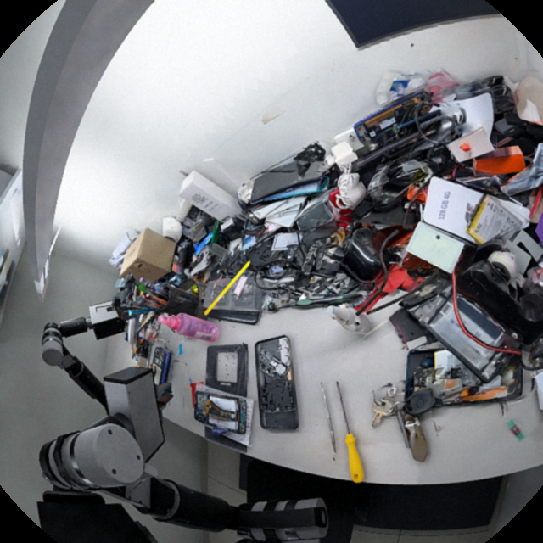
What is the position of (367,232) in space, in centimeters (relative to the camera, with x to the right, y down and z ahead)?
(14.8, -5.9, 34.2)

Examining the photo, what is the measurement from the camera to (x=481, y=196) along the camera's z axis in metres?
0.22

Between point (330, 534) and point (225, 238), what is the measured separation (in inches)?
45.60

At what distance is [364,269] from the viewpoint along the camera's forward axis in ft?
1.09

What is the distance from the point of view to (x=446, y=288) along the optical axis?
26.5 centimetres

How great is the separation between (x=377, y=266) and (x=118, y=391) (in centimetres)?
40.4

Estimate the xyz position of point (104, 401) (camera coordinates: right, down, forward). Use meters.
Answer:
(-0.526, 0.411, 0.542)

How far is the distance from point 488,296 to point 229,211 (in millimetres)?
536

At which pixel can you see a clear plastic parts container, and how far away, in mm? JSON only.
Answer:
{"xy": [240, 293], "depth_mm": 481}

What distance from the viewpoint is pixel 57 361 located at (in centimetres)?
37.1

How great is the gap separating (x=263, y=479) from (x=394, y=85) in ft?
4.38

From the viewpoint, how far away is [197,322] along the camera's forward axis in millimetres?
484

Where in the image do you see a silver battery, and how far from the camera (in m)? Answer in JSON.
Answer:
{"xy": [500, 217], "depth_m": 0.205}

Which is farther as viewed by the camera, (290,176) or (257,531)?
(290,176)

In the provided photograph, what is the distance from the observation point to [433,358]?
0.822 ft

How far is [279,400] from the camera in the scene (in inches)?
14.55

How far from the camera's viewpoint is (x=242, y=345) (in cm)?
46.9

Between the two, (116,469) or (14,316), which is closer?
(116,469)

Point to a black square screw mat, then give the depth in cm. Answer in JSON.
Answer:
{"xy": [226, 387], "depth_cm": 45.7}

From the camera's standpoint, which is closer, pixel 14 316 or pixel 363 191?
pixel 363 191
